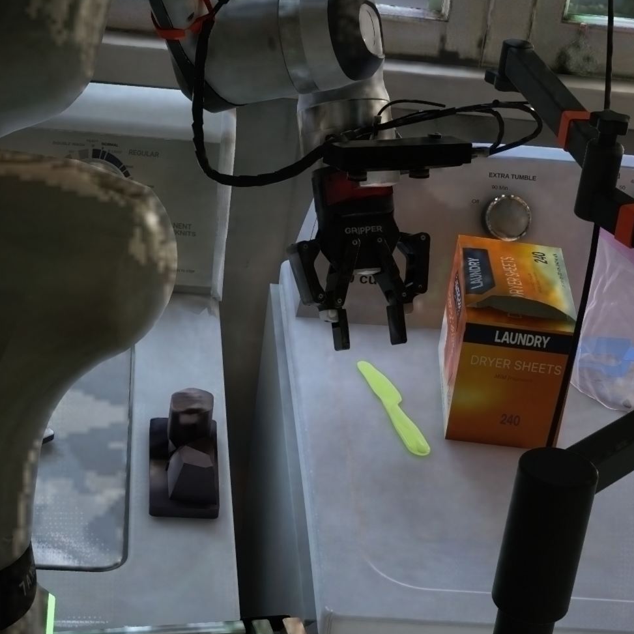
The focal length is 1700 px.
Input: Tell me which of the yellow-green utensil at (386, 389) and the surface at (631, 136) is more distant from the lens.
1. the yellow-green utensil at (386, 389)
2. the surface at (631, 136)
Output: 2. the surface at (631, 136)
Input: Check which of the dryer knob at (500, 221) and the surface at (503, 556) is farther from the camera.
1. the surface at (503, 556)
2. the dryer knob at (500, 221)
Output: 2. the dryer knob at (500, 221)
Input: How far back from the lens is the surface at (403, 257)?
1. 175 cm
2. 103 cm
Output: 1. 175 cm
